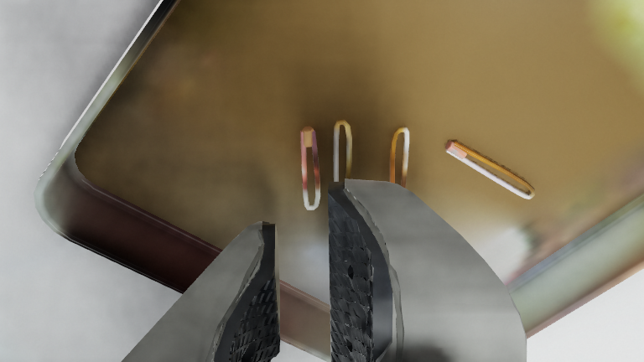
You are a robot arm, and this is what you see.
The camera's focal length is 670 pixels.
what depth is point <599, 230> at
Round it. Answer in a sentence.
Point <599, 230> lies at roughly 16 centimetres from the camera.
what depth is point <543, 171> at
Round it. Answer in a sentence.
Point <543, 171> lies at roughly 15 centimetres from the camera.
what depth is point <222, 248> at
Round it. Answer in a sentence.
Point <222, 248> lies at roughly 16 centimetres from the camera.
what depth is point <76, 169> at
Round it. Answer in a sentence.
Point <76, 169> lies at roughly 15 centimetres from the camera.
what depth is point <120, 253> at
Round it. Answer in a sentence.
Point <120, 253> lies at roughly 15 centimetres from the camera.
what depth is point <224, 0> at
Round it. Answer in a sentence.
Point <224, 0> lies at roughly 12 centimetres from the camera.
